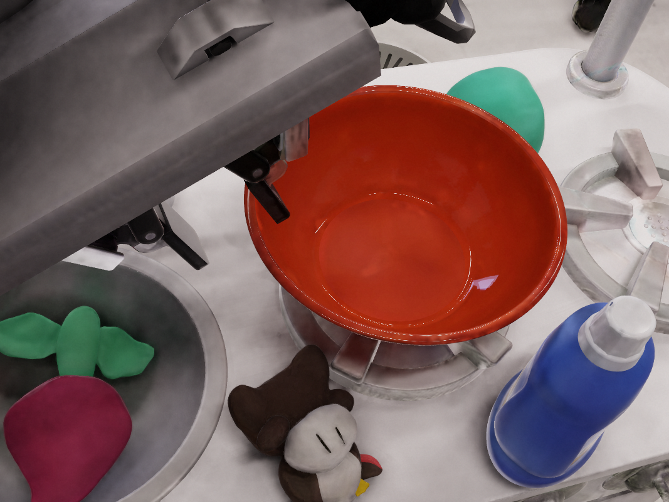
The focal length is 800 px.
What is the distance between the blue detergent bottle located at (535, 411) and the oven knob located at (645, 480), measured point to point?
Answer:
149 millimeters
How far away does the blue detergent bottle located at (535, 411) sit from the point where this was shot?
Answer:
342 millimeters
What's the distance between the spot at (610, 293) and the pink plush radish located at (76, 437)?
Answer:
299 millimeters
